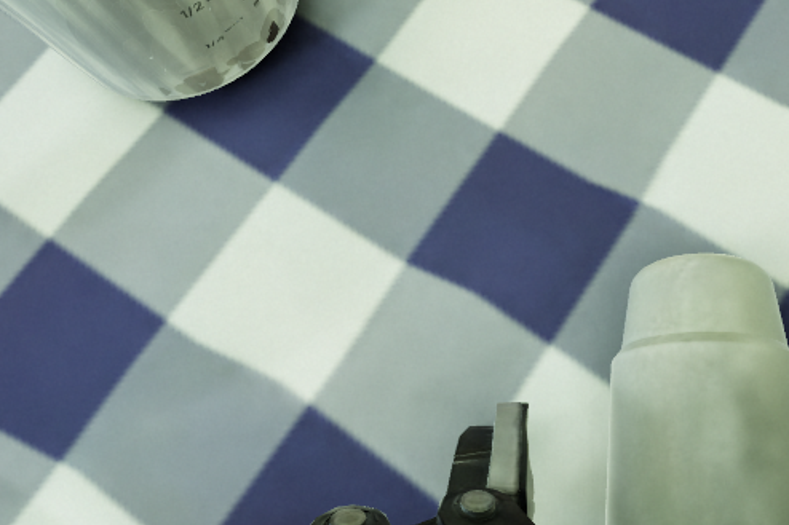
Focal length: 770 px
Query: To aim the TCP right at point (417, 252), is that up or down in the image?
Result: Up
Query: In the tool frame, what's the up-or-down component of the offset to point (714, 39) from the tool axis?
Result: Up by 83mm
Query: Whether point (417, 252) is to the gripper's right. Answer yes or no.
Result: No
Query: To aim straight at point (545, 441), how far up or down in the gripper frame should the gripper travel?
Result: Down by 7mm
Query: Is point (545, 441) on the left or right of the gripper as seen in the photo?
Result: Left
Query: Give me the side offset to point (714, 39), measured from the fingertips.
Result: Right by 17mm
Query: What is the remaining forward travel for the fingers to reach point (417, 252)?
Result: 33mm
